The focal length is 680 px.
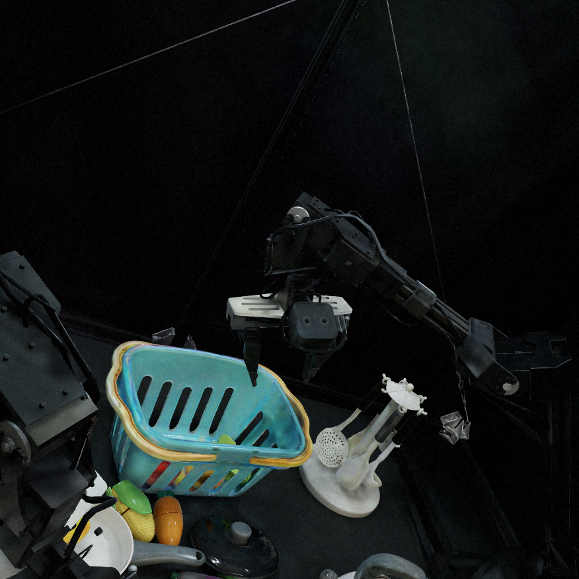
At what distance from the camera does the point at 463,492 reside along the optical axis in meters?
1.215

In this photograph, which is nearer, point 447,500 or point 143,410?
point 143,410

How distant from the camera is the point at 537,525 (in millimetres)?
1173

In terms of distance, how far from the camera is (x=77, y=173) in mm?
935

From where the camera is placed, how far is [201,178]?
3.194 ft

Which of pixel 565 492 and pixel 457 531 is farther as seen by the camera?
pixel 457 531

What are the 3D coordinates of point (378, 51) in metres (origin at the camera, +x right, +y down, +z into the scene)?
(0.117, -0.312, 0.925)

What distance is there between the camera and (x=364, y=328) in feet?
3.882

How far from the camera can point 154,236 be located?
3.313 feet

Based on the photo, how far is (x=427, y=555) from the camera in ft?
3.356

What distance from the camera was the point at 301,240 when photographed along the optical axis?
2.555 feet

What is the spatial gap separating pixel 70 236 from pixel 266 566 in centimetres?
53.1

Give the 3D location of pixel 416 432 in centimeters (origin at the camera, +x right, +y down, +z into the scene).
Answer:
(24.3, 27.5, 130.5)

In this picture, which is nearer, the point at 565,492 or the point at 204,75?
the point at 565,492

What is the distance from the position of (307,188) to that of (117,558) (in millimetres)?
568

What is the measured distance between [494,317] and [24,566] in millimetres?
971

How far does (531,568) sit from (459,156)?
1.946 ft

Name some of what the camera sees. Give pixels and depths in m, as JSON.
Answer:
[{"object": "kitchen utensil", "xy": [357, 467], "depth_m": 1.005}, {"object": "black toy pot lid", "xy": [244, 556], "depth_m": 0.805}, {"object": "teal basket", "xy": [143, 441], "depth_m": 0.751}]
